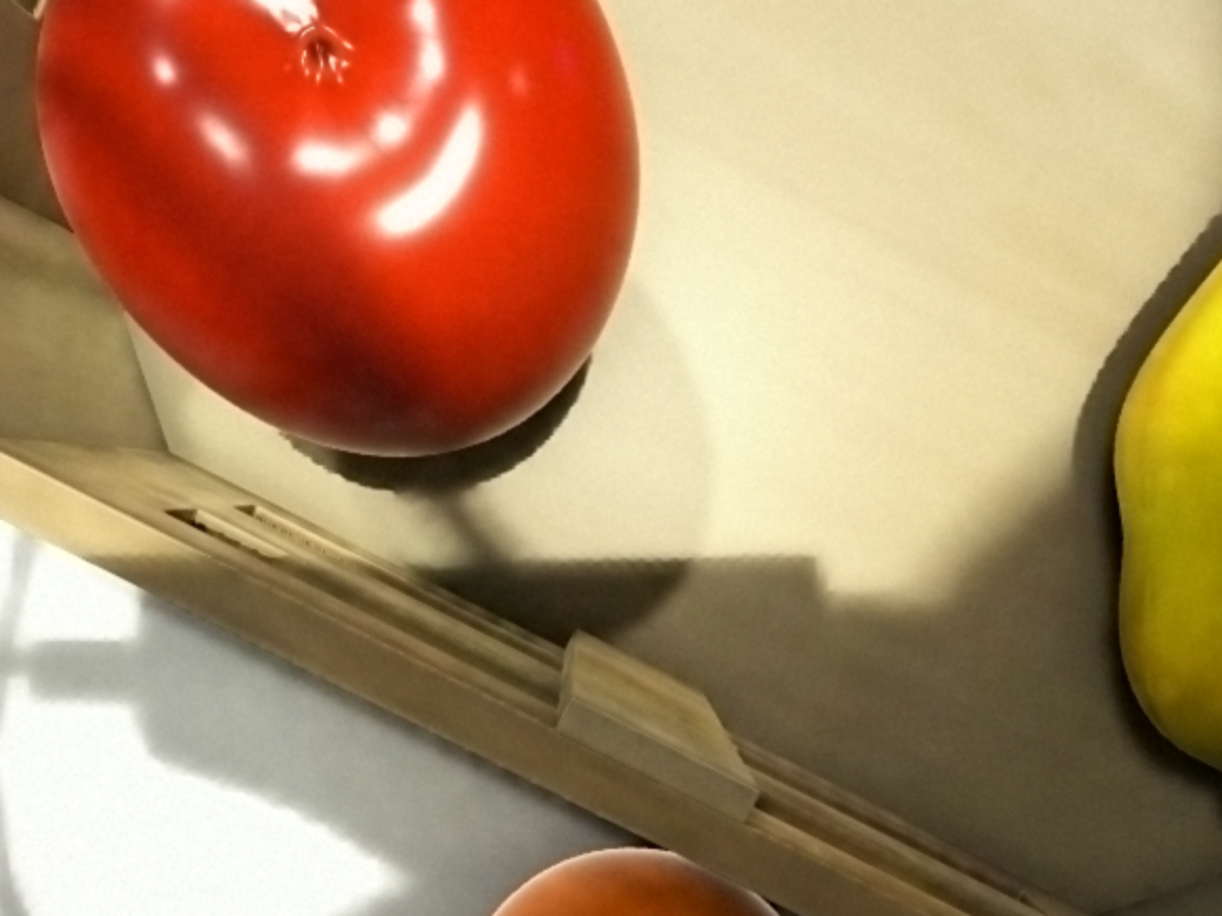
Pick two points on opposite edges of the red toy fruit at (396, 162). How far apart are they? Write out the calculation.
Actual size ≈ 6.3 cm
Endpoints: (46, 162), (639, 162)
Size in pixels = 639 − 46 = 593 px
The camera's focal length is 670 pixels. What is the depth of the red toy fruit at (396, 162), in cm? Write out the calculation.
Distance = focal length × actual size / size in pixels = 670 × 6.3 / 593 = 7.1 cm
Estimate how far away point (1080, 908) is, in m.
0.146
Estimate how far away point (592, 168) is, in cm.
7.5
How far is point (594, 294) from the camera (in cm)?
8.4
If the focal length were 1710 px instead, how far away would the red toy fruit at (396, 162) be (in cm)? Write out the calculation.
Distance = focal length × actual size / size in pixels = 1710 × 6.3 / 593 = 18.2 cm
